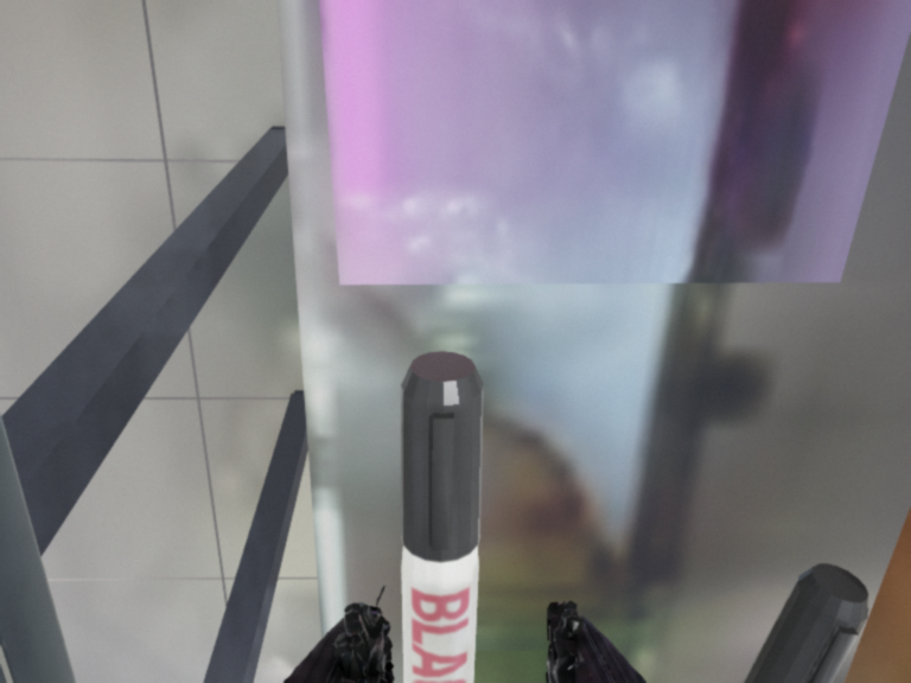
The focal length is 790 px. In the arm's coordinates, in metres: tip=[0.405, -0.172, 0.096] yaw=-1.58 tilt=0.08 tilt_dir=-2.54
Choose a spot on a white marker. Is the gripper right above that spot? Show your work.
White marker: pixel (443, 618)
Spot straight below the gripper: (463, 603)
Error right in the image ≈ -0.003 m
Error up in the image ≈ -0.002 m
Image right, in the arm's axes = (cos(yaw), sin(yaw)) = (cos(-1.58), sin(-1.58)) = (-0.009, -1.000)
Image up, in the arm's axes = (-sin(yaw), cos(yaw)) = (1.000, -0.009)
Move = error right * image right + error up * image up = -0.003 * (-0.009, -1.000) + (-0.002) * (1.000, -0.009) = (-0.002, 0.003) m
Goal = tip + move = (0.405, -0.172) + (-0.002, 0.003) = (0.403, -0.169) m
Length of the move = sqrt((-0.002)^2 + 0.003^2) = 0.004 m
Lined up (within 0.02 m)? 0.004 < 0.02, so yes
